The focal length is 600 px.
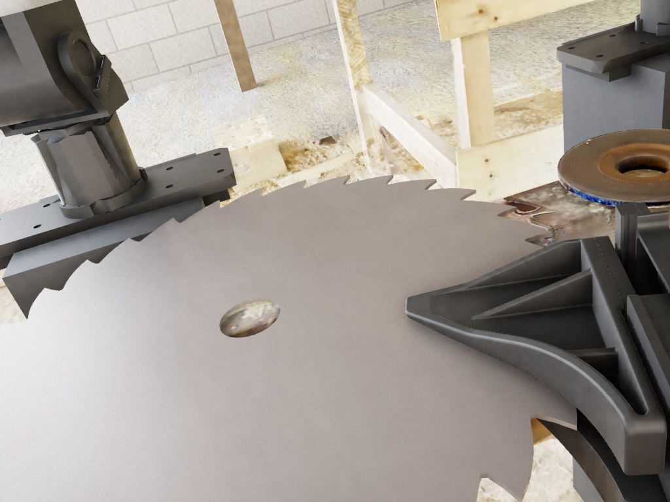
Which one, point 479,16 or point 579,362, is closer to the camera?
point 579,362

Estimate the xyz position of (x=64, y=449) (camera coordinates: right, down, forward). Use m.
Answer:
(-0.108, 0.079, 0.240)

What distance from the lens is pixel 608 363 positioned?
197 millimetres

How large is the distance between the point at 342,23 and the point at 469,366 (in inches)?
62.41

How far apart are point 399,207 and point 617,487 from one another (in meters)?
0.202

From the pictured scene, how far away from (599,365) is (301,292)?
0.146m

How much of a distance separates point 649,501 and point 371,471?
8.3 centimetres

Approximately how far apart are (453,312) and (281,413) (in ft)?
0.267

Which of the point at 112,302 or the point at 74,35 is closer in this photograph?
the point at 112,302

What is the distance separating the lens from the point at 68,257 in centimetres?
40.7

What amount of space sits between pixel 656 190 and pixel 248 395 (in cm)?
21.6

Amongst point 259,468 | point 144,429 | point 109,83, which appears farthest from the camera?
point 109,83

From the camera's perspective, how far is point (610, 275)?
0.217m

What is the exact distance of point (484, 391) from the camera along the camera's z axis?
217mm

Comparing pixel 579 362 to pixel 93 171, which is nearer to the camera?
pixel 579 362

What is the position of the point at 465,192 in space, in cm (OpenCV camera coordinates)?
(7.6, -3.4, 35.1)

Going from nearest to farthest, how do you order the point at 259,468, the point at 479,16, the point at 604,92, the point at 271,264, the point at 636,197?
the point at 259,468 → the point at 636,197 → the point at 271,264 → the point at 604,92 → the point at 479,16

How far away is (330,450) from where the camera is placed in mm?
210

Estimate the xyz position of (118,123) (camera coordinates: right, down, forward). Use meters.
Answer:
(-0.160, -0.095, 0.444)

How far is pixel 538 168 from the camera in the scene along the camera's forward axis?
1.188m

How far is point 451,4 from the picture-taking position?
38.91 inches

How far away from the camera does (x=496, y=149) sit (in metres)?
1.148

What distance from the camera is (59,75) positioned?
1.219 ft
